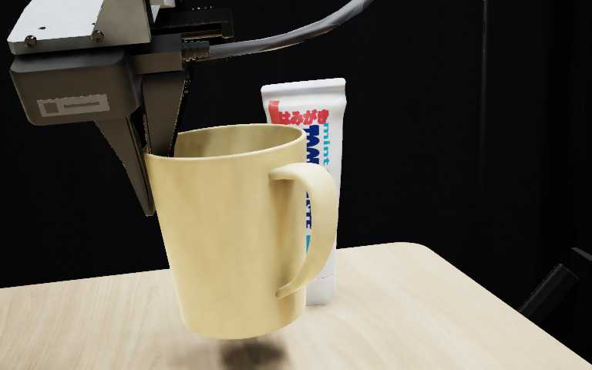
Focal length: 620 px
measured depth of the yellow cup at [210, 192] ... 1.0 feet
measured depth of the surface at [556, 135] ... 4.7 feet
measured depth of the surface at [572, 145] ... 4.7 feet
